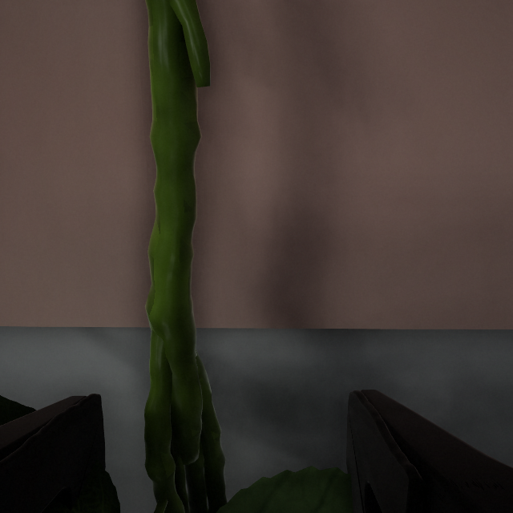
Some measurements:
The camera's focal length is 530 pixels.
| the point at (434,400) offset from gripper (L/R) | 0.040 m right. |
| the point at (125,155) left or right of hand | Left. |
| the point at (117,357) axial distance ahead of gripper | 0.016 m. |
| the point at (117,357) left/right of gripper | Left. |
